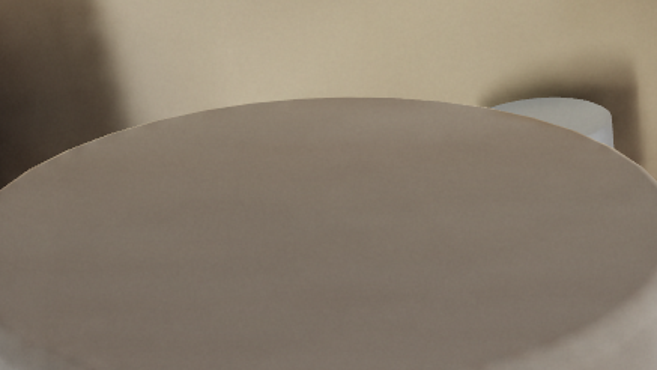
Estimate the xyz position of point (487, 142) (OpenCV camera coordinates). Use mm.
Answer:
(11, -3, 57)

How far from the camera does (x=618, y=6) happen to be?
254mm

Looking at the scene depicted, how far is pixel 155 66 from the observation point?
26.5 cm

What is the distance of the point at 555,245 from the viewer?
0.043 meters

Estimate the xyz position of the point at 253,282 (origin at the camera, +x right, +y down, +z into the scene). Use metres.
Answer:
(-0.003, 0.004, 0.041)

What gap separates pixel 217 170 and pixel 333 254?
0.014 m

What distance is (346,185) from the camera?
0.167ft

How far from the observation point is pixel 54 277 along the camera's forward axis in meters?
0.042

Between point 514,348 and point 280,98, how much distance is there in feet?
0.778

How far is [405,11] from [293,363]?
0.759 ft

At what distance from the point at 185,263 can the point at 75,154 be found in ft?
0.063

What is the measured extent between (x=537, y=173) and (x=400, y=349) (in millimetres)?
20

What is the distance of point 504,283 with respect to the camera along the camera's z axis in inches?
1.55

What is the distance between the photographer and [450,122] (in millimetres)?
61

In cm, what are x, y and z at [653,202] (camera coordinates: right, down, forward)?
(1.8, 0.1, 4.7)

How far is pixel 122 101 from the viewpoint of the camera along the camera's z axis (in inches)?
10.62

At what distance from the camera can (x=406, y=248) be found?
0.141ft
